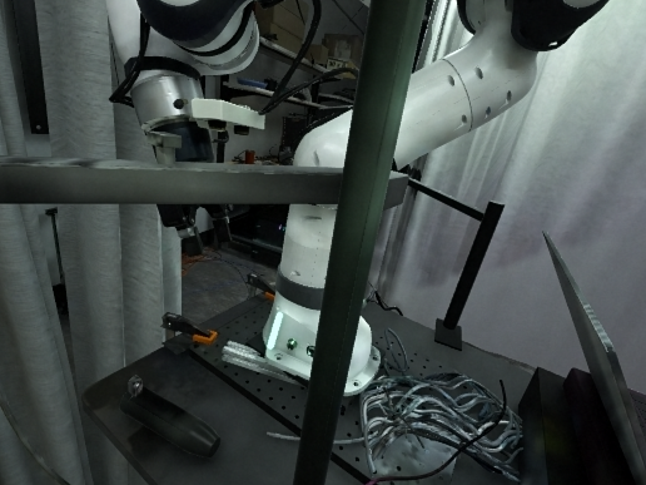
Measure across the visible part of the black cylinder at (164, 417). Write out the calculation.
Actual span ≈ 15.2 cm
Edges: (126, 392), (215, 452)
Span in pixels = √((215 − 126)² + (452 − 392)²) = 107 px
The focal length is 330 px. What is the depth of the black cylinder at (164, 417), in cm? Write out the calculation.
Distance from the camera = focal length × actual span ÷ span in pixels = 330 × 15.2 ÷ 107 = 46.9 cm
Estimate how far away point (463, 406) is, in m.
0.526
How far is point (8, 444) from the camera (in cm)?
61.3
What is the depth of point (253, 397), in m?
0.515
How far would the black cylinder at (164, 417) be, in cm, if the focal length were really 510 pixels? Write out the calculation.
Distance from the camera = focal length × actual span ÷ span in pixels = 510 × 15.2 ÷ 107 = 72.4 cm
